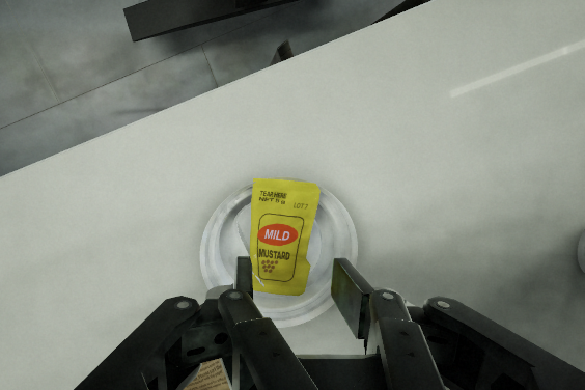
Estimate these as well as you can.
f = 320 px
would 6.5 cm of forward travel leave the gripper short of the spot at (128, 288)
no
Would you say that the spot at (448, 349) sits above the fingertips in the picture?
no
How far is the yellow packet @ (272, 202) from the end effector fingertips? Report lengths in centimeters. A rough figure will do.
4 cm
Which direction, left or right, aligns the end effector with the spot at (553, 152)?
right
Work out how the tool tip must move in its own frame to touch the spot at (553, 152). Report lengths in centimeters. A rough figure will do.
17 cm right; 6 cm up; 4 cm forward
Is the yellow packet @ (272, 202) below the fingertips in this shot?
no
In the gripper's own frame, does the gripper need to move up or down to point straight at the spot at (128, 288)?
down
